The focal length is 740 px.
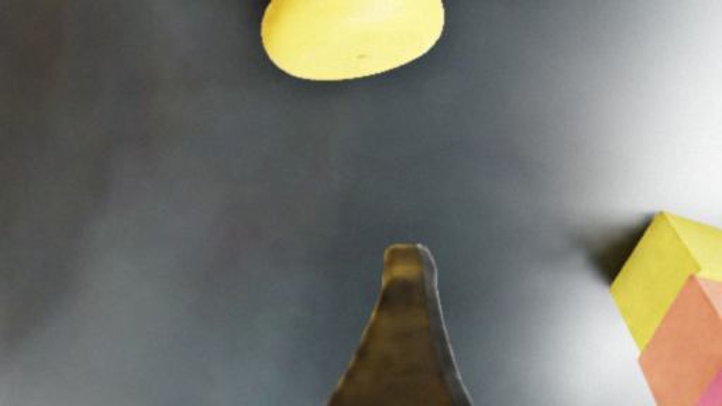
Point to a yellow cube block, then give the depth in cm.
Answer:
(697, 250), 22.2 cm

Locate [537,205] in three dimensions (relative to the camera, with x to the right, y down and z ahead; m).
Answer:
(0.058, 0.001, 0.241)

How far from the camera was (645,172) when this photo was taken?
235mm

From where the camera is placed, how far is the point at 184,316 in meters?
0.266

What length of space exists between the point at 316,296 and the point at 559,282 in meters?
0.085

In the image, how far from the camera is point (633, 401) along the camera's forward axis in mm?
283

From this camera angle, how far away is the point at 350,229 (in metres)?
0.247

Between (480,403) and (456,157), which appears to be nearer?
(456,157)

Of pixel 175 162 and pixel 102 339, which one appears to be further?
pixel 102 339

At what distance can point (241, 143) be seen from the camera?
9.12 inches

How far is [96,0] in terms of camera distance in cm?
21.0

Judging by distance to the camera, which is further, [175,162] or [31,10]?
[175,162]

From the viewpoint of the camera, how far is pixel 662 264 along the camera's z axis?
231 millimetres

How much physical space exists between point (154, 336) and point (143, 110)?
0.294 ft

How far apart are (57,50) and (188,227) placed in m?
0.069

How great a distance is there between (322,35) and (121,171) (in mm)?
97

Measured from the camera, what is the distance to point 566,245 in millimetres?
249

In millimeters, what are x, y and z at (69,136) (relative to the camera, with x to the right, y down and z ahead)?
(-91, -21, 231)
